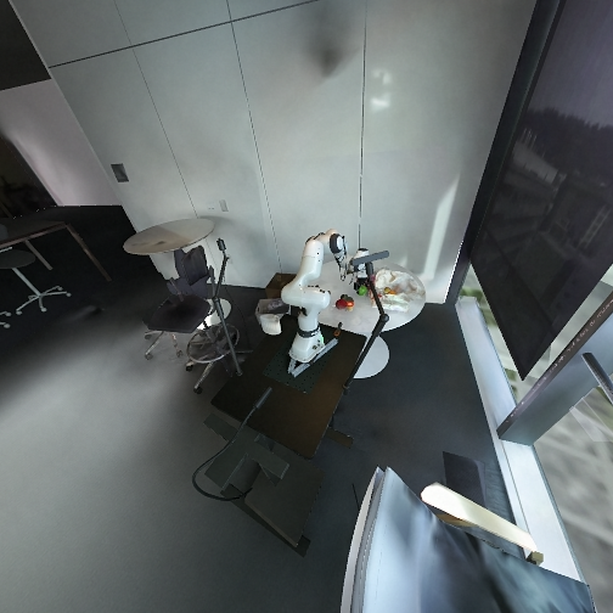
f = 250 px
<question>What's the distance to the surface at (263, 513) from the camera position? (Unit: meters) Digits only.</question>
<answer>1.44</answer>
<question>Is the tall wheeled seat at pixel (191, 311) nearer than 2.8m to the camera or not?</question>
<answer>Yes</answer>
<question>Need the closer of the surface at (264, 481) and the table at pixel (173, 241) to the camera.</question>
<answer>surface at (264, 481)</answer>
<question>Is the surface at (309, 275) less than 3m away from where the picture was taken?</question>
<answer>Yes</answer>
